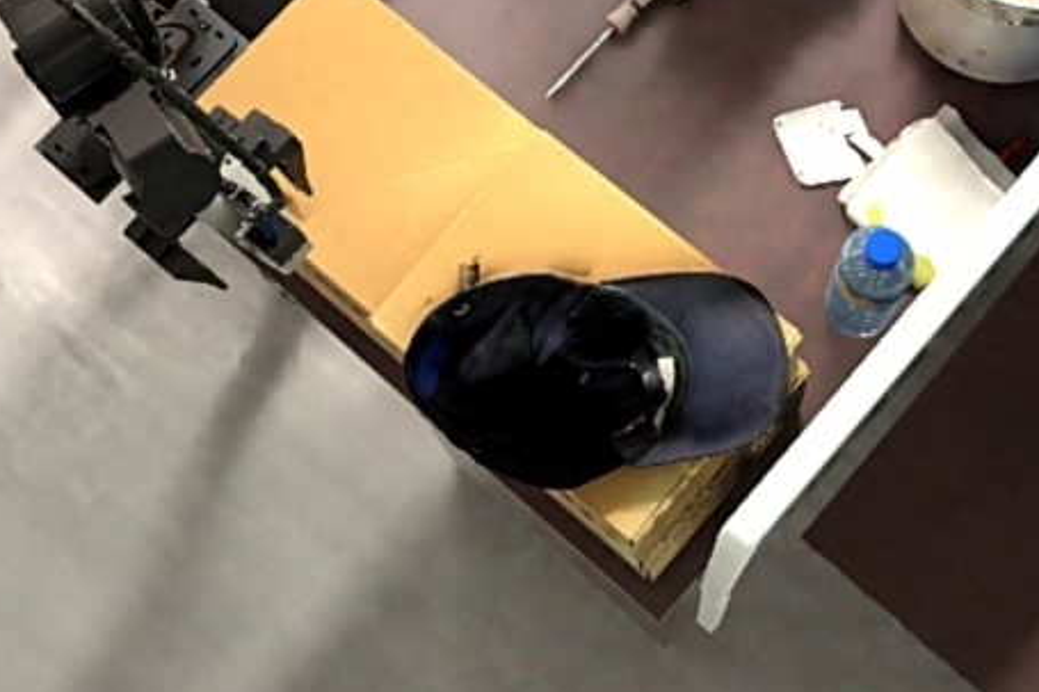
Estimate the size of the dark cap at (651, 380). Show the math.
Real size ≈ 29.6 cm
Opposite edges: (404, 373), (787, 385)
Apparent size = √((787 − 404)² + (385 − 373)²) = 383 px
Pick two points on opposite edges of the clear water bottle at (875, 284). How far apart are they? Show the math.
Real size ≈ 6.2 cm
Opposite edges: (836, 264), (901, 297)
Apparent size = √((901 − 836)² + (297 − 264)²) = 73 px
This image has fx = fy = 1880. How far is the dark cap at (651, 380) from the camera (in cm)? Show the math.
Depth = focal length × real size ÷ apparent size = 1880 × 29.6 ÷ 383 = 145.3 cm
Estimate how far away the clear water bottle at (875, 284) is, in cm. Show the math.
Depth = focal length × real size ÷ apparent size = 1880 × 6.2 ÷ 73 = 159.7 cm
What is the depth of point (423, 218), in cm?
157.5
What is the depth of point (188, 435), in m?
2.457
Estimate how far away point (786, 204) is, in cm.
177.4
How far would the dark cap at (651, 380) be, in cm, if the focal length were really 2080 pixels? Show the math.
Depth = focal length × real size ÷ apparent size = 2080 × 29.6 ÷ 383 = 160.8 cm
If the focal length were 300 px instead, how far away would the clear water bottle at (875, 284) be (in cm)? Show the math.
Depth = focal length × real size ÷ apparent size = 300 × 6.2 ÷ 73 = 25.5 cm
